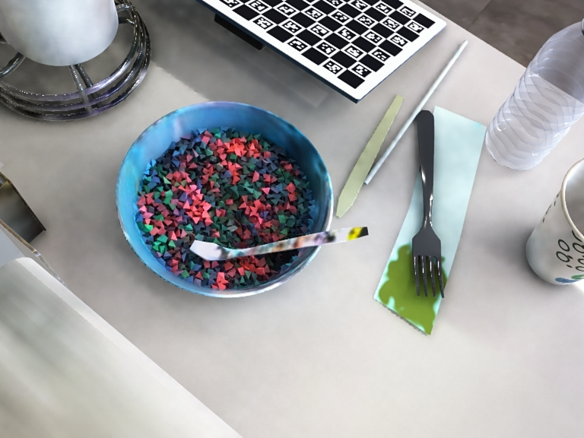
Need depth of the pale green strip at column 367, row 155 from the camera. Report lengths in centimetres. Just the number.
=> 62.4
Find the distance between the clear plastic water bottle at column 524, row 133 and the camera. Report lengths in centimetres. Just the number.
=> 57.1
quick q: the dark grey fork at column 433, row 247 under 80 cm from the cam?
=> Yep
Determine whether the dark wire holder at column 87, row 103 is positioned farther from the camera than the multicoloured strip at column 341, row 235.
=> Yep
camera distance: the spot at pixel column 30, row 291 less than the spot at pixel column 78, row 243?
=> Yep
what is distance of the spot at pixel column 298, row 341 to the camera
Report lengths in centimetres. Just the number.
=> 54.9
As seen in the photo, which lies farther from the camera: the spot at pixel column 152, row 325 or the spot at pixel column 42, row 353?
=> spot at pixel column 152, row 325
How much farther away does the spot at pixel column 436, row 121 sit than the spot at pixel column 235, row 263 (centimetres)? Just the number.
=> 12.0
